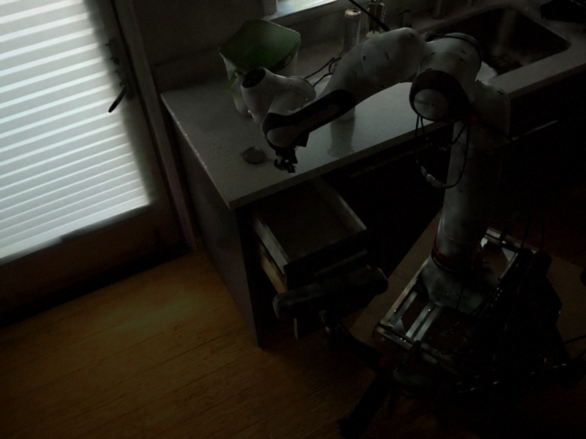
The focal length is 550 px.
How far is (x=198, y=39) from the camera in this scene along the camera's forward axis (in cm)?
194.6

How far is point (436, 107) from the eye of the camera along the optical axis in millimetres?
1053

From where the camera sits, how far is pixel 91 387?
2.223 metres

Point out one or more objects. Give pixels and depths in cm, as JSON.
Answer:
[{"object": "small strainer", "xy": [255, 153], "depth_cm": 171.4}]

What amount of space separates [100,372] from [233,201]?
3.662ft

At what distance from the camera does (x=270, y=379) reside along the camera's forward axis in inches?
87.36

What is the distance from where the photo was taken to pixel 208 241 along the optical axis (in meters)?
2.465

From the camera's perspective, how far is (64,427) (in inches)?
83.42

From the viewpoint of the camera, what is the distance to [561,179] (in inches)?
102.92

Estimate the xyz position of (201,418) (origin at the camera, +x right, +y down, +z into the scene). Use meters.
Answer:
(-0.349, 0.764, 2.121)

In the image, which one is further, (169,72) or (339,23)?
(339,23)

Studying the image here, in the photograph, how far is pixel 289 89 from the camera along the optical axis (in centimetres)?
132.3

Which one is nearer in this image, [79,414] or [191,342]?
[79,414]

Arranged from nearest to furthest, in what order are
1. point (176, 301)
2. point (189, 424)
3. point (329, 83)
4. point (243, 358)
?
point (329, 83) → point (189, 424) → point (243, 358) → point (176, 301)

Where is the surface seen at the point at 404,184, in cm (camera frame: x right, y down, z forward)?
(40.5, -12.7, 201.9)

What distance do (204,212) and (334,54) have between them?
2.640 feet

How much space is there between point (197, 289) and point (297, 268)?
3.668 ft

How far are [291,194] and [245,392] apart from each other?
2.816ft
